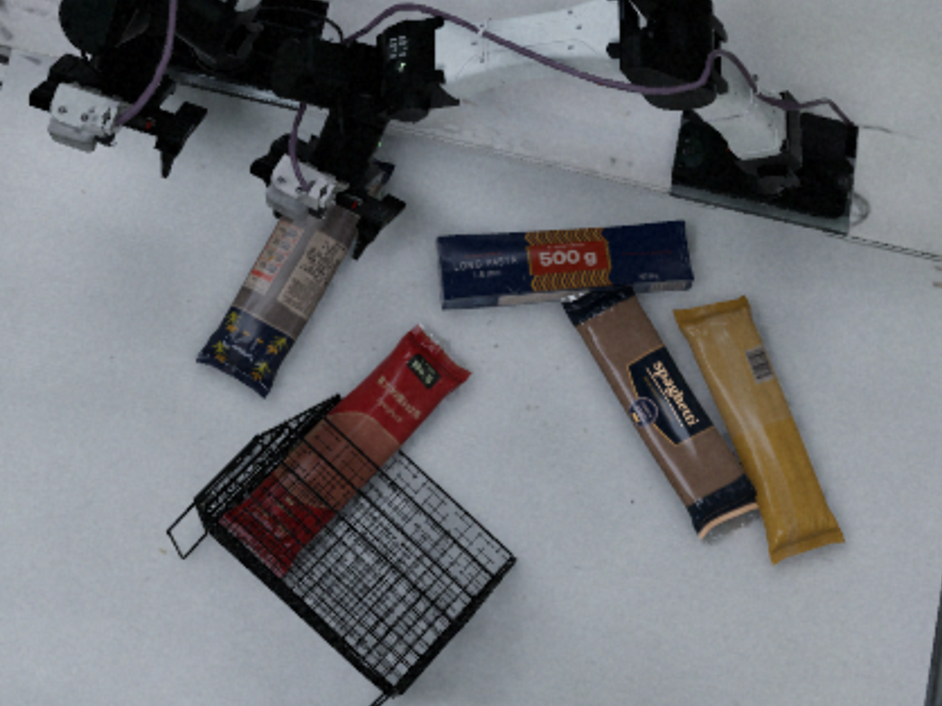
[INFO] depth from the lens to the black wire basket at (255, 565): 158cm
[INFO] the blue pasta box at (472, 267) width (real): 7cm
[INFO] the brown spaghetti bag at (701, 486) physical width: 7cm
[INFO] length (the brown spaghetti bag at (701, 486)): 30cm
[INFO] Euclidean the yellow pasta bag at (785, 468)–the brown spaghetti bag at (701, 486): 9cm
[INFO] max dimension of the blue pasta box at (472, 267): 27cm
